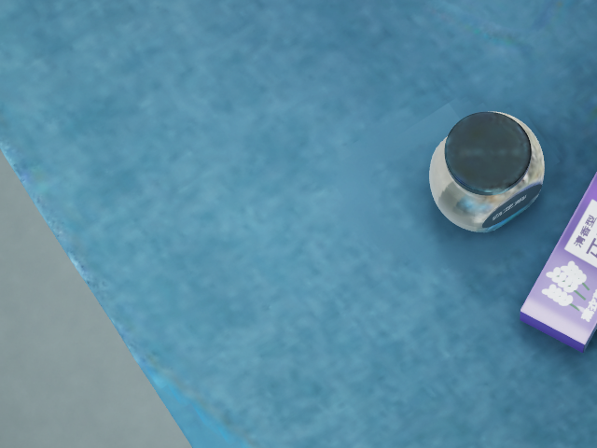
<question>What's the range from the camera to the point at x=534, y=174?
[A] 1.41 metres [B] 6.61 metres [C] 3.06 metres</question>
<answer>[A] 1.41 metres</answer>
<question>i need the depth for the point at x=579, y=227
[A] 1.43 metres [B] 0.75 metres [C] 0.21 metres [D] 0.40 metres</question>
<answer>[A] 1.43 metres</answer>
<question>Please give distance of the point at x=481, y=187 from the point at x=534, y=174.
[A] 0.03 metres [B] 0.05 metres [C] 0.15 metres [D] 0.09 metres</question>
<answer>[B] 0.05 metres</answer>
<question>the depth at the point at x=481, y=187?
[A] 0.71 metres [B] 5.31 metres [C] 2.71 metres [D] 1.39 metres</question>
<answer>[D] 1.39 metres</answer>
